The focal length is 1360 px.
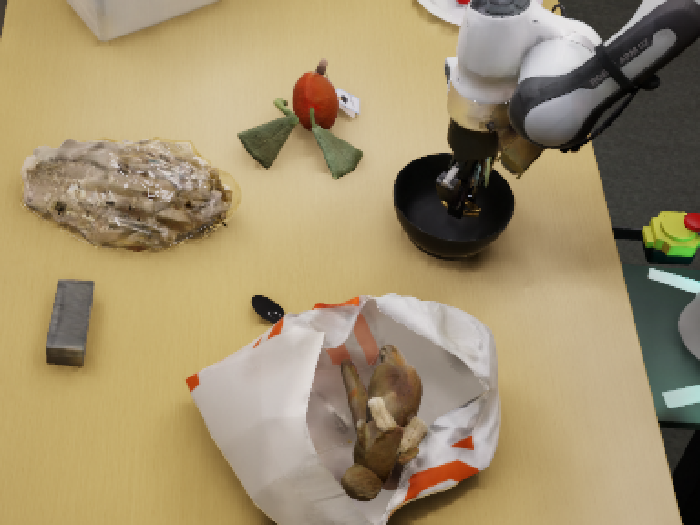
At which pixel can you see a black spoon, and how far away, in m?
(268,308), 1.793 m

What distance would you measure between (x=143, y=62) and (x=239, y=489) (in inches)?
30.74

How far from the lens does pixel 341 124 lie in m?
2.055

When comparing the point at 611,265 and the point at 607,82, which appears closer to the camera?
the point at 607,82

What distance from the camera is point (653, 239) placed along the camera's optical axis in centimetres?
203.9

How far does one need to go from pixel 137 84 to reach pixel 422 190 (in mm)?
472

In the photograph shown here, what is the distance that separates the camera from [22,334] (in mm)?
1729

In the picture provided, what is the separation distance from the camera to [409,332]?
1702mm

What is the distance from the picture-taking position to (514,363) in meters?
1.783

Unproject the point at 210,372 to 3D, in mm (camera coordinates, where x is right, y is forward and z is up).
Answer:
(-164, 1597, -129)

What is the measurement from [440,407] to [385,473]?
0.599 ft

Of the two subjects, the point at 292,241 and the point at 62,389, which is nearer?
the point at 62,389

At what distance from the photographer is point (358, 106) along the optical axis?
207.7 centimetres

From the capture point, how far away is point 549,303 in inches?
73.20

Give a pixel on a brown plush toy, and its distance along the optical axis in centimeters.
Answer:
(398, 411), 157.3 centimeters

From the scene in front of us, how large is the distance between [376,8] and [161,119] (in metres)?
0.450

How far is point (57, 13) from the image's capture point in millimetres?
2159

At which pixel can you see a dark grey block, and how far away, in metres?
[64, 319], 1.708 metres

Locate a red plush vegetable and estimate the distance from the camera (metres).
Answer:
[327,102], 1.990 metres

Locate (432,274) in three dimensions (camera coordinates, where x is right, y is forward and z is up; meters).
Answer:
(0.114, 1.872, -0.016)

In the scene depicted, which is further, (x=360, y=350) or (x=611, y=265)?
(x=611, y=265)
